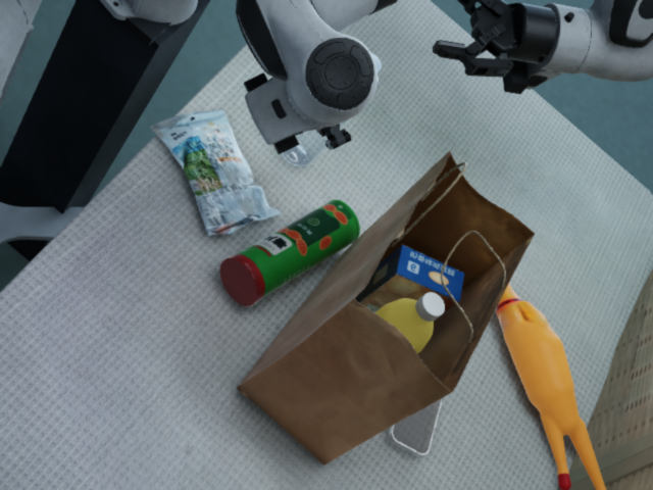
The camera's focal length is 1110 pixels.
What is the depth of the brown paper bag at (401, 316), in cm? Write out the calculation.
True size ≈ 38.5 cm
Endpoints: (295, 438), (498, 207)
Size in pixels = sqrt((498 - 295)^2 + (438 - 207)^2) = 308 px
Distance = focal length * true size / size in pixels = 1110 * 38.5 / 308 = 138.8 cm
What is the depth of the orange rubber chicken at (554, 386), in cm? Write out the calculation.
True size ≈ 6.8 cm
Endpoints: (528, 397), (573, 380)
Size in pixels = sqrt((573 - 528)^2 + (397 - 380)^2) = 48 px
Distance = focal length * true size / size in pixels = 1110 * 6.8 / 48 = 157.2 cm
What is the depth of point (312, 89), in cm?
108.8
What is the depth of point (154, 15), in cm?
159.8
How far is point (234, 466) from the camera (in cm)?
135.7
